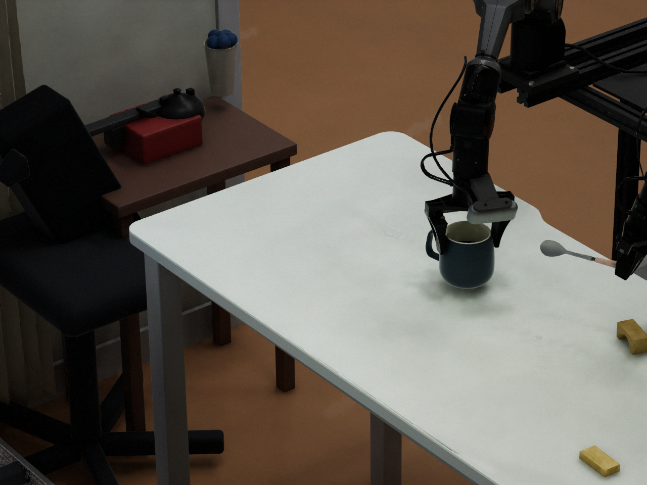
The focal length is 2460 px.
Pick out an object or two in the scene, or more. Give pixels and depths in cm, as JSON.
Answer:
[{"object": "red box", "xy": [139, 140], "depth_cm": 475.2}, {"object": "spoon", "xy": [554, 248], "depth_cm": 388.4}, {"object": "teapot", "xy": [181, 103], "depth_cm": 481.3}, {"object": "dark blue mug", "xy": [471, 271], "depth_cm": 395.9}, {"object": "cup", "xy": [217, 60], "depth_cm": 489.9}]

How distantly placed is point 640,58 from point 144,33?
1.034 meters

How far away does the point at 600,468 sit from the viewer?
11.611ft

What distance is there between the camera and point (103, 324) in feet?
14.778

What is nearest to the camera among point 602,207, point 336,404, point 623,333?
point 623,333

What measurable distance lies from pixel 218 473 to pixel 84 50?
873mm

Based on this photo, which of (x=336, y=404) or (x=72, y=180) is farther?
(x=336, y=404)

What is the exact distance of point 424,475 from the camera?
4.850 m

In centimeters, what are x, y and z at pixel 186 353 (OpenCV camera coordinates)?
(-29.1, 23.8, 525.3)

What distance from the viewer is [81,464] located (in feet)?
16.072

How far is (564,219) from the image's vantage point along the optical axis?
574.6cm

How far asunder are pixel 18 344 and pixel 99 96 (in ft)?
1.714

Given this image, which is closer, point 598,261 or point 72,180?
point 598,261

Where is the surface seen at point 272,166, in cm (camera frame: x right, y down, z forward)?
(-10.0, -14.9, 486.9)

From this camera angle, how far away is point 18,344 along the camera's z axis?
492.4cm

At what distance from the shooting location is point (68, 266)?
4.585 m

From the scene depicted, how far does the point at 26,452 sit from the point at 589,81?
1401 millimetres

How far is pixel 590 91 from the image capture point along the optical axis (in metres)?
4.355
